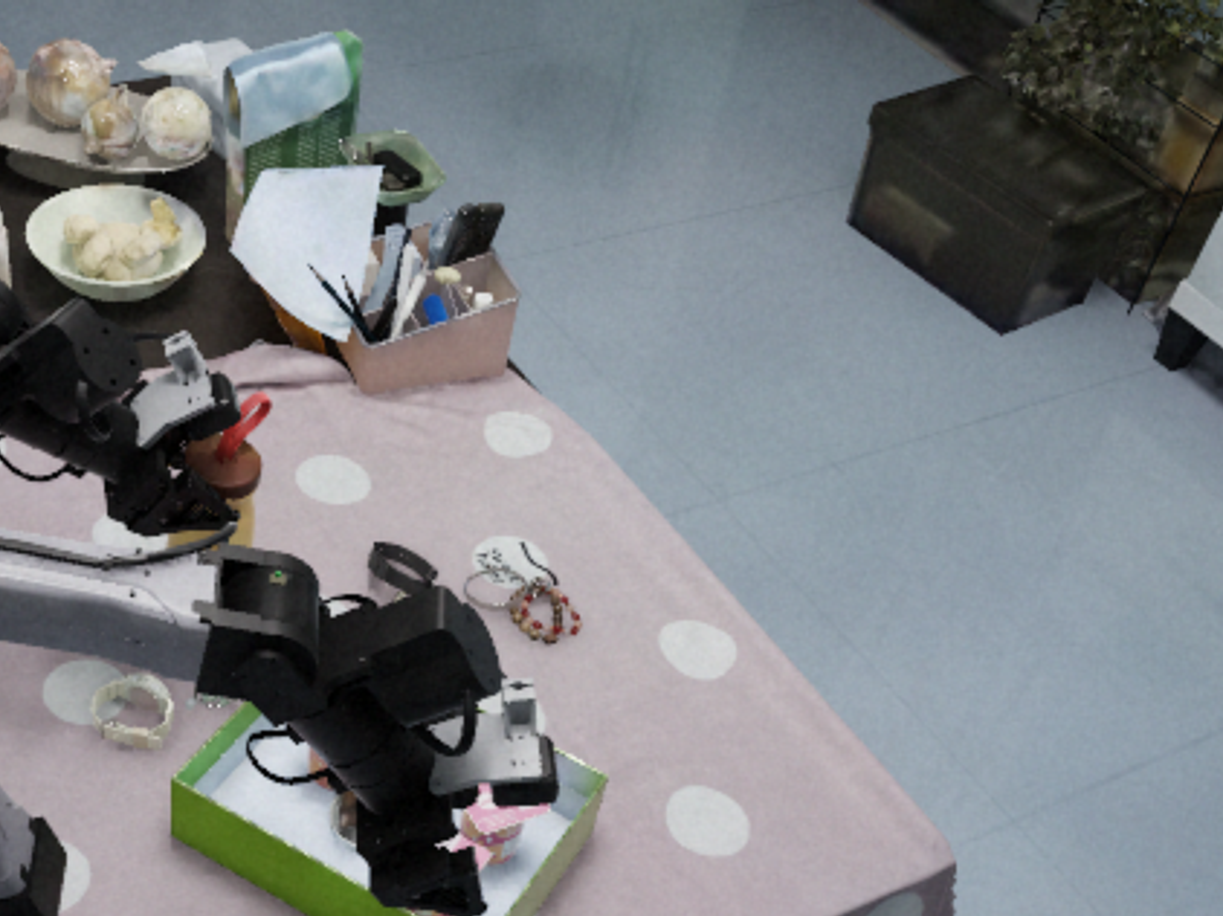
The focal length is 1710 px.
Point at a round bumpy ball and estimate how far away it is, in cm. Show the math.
Location: (65, 85)
Edges: (49, 119), (86, 45)
Size in pixels = √((86 - 49)² + (119 - 45)²) = 83 px
True size ≈ 9.2 cm
Depth = focal length · true size / size in pixels = 1710 · 9.2 / 83 = 189.5 cm
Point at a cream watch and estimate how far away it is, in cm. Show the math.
Location: (155, 697)
Edges: (92, 697), (173, 719)
Size in pixels = √((173 - 92)² + (719 - 697)²) = 84 px
True size ≈ 7.1 cm
Depth = focal length · true size / size in pixels = 1710 · 7.1 / 84 = 144.5 cm
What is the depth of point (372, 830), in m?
1.06
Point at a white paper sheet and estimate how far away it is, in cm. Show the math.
Location: (305, 207)
Edges: (234, 232), (367, 254)
Size in pixels = √((367 - 234)² + (254 - 232)²) = 135 px
True size ≈ 13.8 cm
Depth = focal length · true size / size in pixels = 1710 · 13.8 / 135 = 174.8 cm
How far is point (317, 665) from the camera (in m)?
0.95
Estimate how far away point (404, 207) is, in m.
1.86
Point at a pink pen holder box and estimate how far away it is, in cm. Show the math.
Location: (465, 346)
Edges: (359, 391), (521, 294)
Size in pixels = √((521 - 359)² + (391 - 294)²) = 189 px
True size ≈ 19.2 cm
Depth = focal length · true size / size in pixels = 1710 · 19.2 / 189 = 173.7 cm
